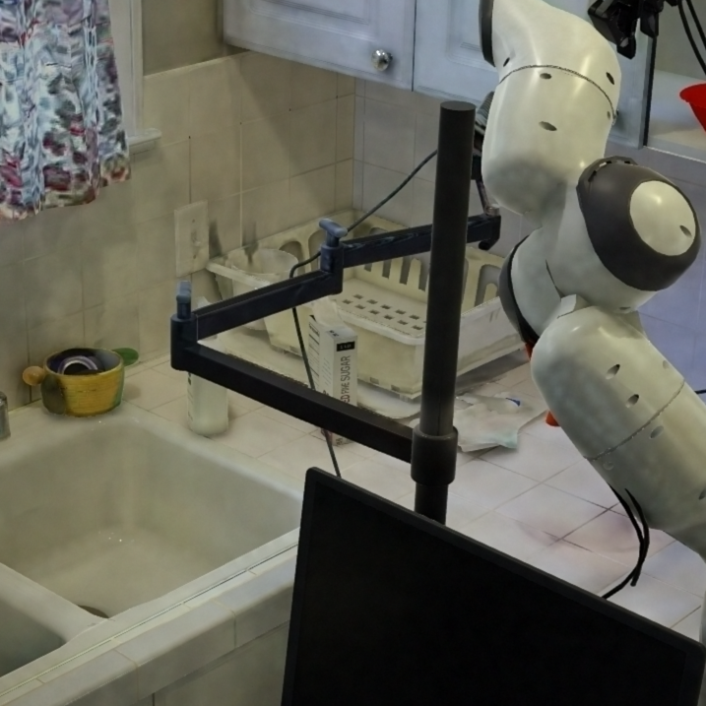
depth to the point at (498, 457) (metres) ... 2.61
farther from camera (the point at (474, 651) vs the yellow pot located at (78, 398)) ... yellow pot located at (78, 398)
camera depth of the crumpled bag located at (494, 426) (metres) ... 2.69
